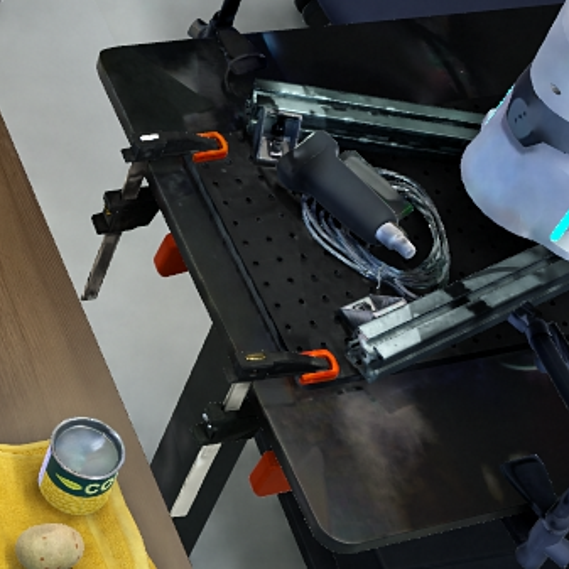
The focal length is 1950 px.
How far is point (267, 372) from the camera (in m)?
1.72
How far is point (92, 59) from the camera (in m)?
3.10
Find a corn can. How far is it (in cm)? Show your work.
Location: (78, 446)
Opposite edges: (59, 509), (100, 420)
Apparent size = √((100 − 59)² + (509 − 420)²) = 98 px
True size ≈ 8.4 cm
Depth = focal length × true size ÷ apparent size = 1950 × 8.4 ÷ 98 = 167.1 cm
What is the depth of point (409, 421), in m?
1.75
